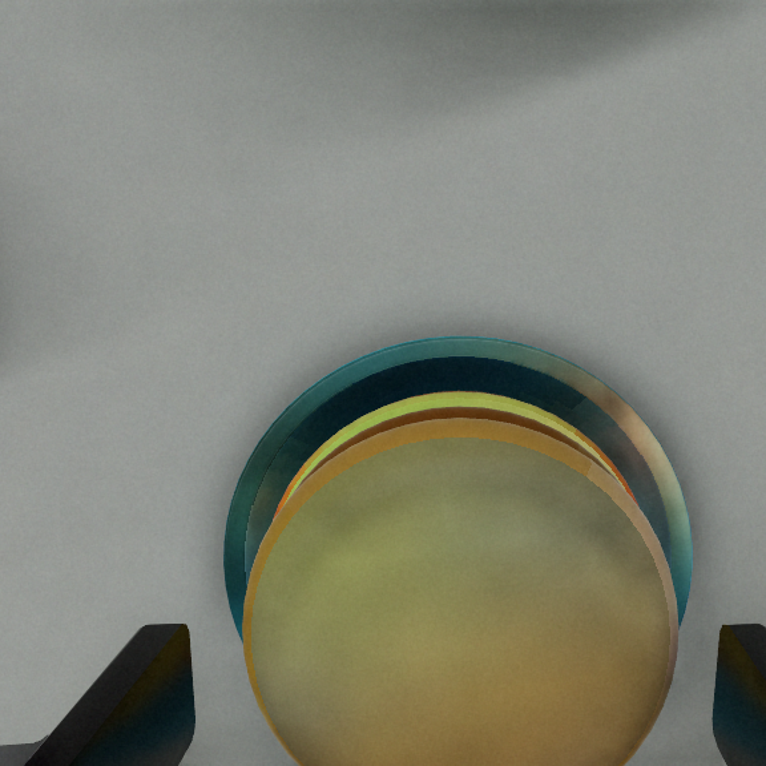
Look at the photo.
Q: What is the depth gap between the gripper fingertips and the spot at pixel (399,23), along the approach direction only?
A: ~6.3 cm
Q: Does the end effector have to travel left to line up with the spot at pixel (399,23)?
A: yes
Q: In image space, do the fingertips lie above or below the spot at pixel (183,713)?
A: above
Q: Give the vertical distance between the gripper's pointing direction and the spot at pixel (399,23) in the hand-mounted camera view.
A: 12.2 cm up
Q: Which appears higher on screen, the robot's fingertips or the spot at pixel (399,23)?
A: the spot at pixel (399,23)
